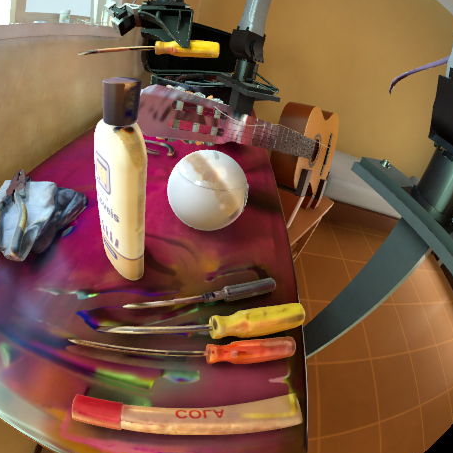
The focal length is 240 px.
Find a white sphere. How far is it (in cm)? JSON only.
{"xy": [212, 182], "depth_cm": 25.6}
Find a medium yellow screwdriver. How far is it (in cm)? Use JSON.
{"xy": [270, 320], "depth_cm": 18.0}
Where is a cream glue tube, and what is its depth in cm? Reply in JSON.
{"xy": [263, 415], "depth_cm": 11.9}
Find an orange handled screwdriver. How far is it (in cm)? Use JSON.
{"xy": [216, 354], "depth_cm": 15.7}
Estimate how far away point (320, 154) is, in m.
0.802
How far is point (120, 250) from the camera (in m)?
0.194
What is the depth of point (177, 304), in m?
0.200
